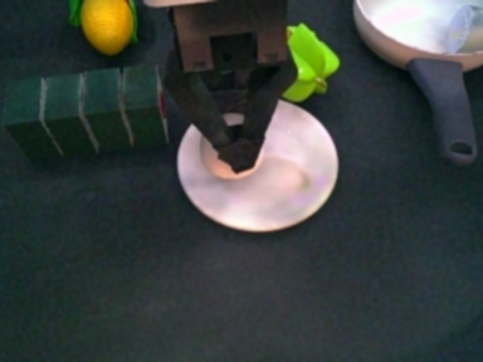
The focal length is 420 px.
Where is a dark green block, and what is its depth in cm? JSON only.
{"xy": [28, 109], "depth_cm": 24.5}
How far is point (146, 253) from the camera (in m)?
0.24
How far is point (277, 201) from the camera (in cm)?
25.2
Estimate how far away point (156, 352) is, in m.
0.21
